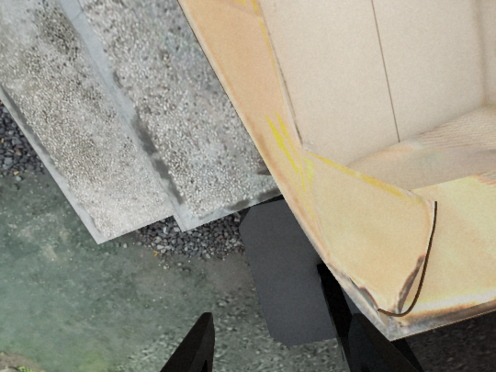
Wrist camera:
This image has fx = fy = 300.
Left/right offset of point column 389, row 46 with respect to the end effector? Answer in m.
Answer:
Right: 0.155 meters.
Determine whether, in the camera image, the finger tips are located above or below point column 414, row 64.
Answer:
Below.
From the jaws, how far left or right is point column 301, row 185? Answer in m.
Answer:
Right: 0.019 meters.
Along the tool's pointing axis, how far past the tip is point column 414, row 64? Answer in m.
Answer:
0.369 meters.
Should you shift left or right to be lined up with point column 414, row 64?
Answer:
Right.
